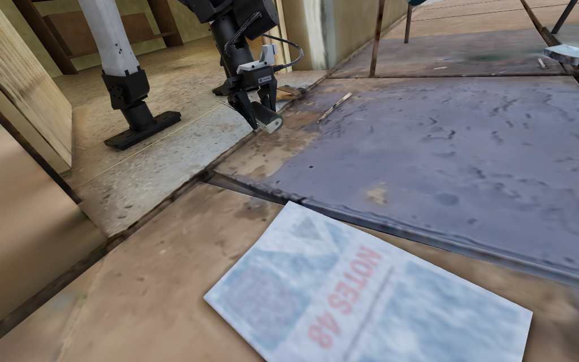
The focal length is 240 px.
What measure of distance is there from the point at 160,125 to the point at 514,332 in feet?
2.50

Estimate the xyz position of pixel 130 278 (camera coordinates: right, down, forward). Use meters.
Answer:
(-0.197, 0.121, 0.298)

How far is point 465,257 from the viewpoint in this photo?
251 mm

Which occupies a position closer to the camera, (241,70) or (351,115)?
(241,70)

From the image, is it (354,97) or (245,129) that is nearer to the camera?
(245,129)

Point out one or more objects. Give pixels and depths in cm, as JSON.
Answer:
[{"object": "wide wooden brush", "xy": [286, 91], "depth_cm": 70.7}, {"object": "metal chair", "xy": [379, 22], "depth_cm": 70.2}, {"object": "dark grey cylinder", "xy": [261, 111], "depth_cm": 48.5}]

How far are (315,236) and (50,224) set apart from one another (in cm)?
32.5

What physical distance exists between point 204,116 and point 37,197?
47.5 cm

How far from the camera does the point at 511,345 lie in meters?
0.18

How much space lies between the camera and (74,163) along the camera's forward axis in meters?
0.59

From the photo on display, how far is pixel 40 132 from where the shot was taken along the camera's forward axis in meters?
0.47

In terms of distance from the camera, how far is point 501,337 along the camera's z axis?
18.7 cm

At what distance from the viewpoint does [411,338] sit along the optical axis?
0.20 m

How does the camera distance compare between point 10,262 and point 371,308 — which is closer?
point 371,308

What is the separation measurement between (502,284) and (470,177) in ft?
0.54

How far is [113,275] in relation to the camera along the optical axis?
0.31 meters

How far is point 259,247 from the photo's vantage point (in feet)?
0.97

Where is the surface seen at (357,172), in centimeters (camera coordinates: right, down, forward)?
(11.1, -1.3, 39.2)
